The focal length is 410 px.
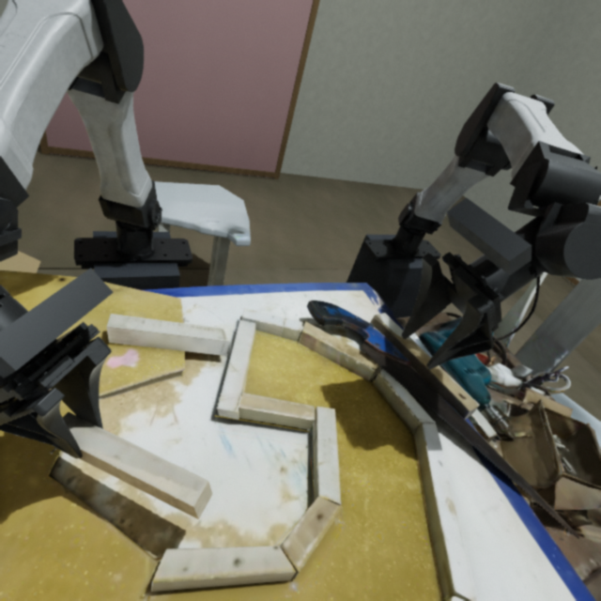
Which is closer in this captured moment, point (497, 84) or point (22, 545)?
point (22, 545)

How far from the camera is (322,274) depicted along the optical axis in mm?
2110

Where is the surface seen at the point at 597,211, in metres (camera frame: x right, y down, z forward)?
(0.280, -0.083, 0.388)

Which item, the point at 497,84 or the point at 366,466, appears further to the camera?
the point at 497,84

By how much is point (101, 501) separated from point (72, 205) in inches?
74.80

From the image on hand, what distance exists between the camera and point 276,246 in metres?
2.203

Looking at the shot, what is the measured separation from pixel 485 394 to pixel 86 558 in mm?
636

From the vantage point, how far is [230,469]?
0.507 m

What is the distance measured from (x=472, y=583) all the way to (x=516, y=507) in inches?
6.36

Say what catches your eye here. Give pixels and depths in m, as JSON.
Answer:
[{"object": "light wooden block", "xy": [196, 496], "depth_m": 0.380}, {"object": "stool", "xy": [185, 208], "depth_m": 1.354}, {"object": "hand saw", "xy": [426, 394], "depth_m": 0.655}]

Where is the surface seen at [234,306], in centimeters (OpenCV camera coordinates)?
(-11.6, 1.1, 72.4)

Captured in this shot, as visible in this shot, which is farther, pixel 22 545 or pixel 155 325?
pixel 155 325

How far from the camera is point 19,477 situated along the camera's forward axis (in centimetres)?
43.7

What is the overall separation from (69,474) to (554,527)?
2.246 feet

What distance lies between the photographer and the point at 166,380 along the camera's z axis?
0.577m

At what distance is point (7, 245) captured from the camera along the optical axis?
321mm

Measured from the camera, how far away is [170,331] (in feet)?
1.901

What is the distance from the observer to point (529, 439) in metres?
0.689
